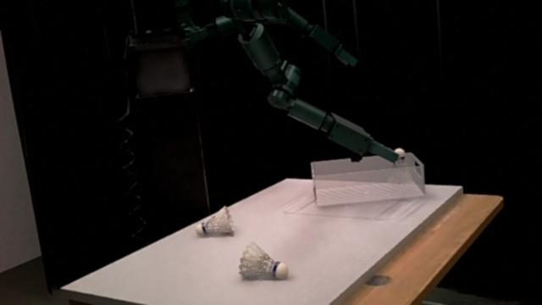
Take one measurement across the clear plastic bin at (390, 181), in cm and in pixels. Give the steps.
Real size: about 25.5 cm
Opposite edges: (313, 184), (424, 173)
Size in pixels = sqrt((424 - 313)^2 + (184 - 173)^2) = 112 px
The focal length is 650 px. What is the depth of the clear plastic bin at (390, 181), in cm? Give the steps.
Distance = focal length * real size / size in pixels = 650 * 25.5 / 112 = 148.0 cm
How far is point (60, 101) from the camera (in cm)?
301.4
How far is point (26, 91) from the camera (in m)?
2.877
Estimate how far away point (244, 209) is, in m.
1.561
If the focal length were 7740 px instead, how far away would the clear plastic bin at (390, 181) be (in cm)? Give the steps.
Distance = focal length * real size / size in pixels = 7740 * 25.5 / 112 = 1762.2 cm
